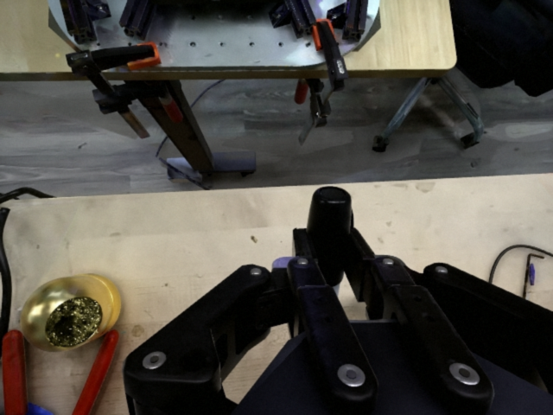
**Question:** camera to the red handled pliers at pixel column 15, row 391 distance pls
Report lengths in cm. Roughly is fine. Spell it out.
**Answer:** thirty centimetres

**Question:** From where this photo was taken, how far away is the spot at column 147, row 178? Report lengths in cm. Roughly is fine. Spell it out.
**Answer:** one hundred twenty-two centimetres

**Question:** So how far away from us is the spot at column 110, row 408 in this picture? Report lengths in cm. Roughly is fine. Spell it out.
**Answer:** thirty-two centimetres

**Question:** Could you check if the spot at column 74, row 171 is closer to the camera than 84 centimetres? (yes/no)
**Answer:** no

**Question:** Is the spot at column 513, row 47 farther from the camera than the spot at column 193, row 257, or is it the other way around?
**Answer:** the spot at column 513, row 47

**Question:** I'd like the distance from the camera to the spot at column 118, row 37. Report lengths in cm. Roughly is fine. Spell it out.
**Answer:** forty-two centimetres

